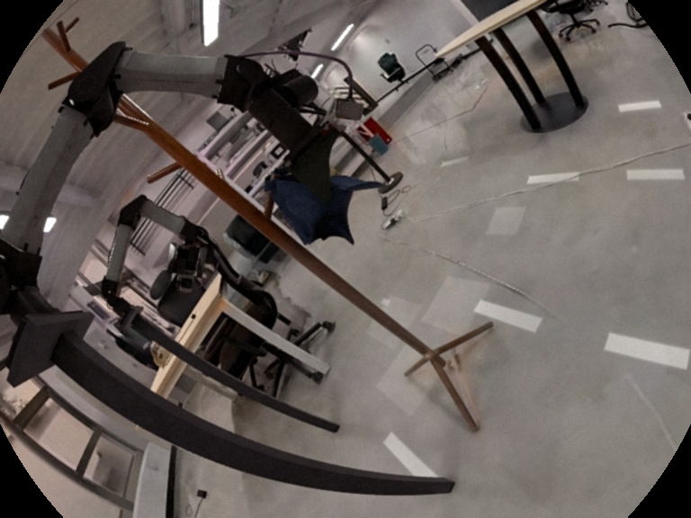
Question: depth from camera for the brown wooden coat rack at x=231, y=197
Measure in cm. Roughly is fine. Return JSON.
Answer: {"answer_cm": 46}

Question: Please report the distance between the lens and point x=388, y=374. Measure in cm. Roughly is fine. Return JSON.
Answer: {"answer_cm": 107}

Question: In this picture, how far from the camera is the office chair at x=240, y=358? Measure in cm. Roughly is fine. Return JSON.
Answer: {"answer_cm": 123}

